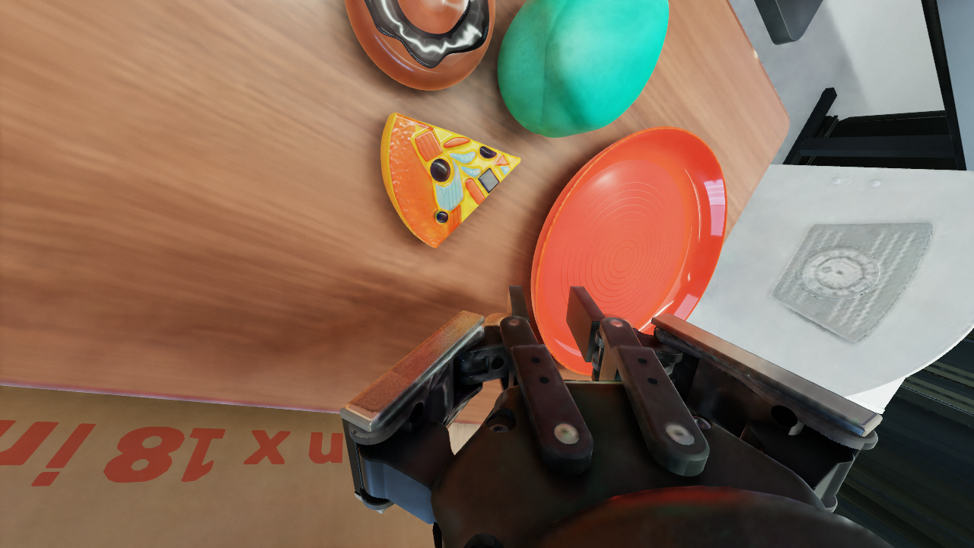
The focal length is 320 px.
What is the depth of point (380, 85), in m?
0.147
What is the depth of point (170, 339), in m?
0.144
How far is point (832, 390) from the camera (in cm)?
34.1
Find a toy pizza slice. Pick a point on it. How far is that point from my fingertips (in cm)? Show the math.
Where the fingertips would meet: at (545, 302), depth ≈ 17.4 cm
Toy pizza slice: at (439, 181), depth ≈ 15.6 cm
Forward = object depth - fingertip depth = 15.6 - 17.4 = -1.8 cm
Right of the fingertips ≈ -5.3 cm
Down from the fingertips ≈ -6.0 cm
Total distance = √(forward² + right² + down²) = √((-1.8)² + (-5.3)² + (-6.0)²) = 8.2 cm
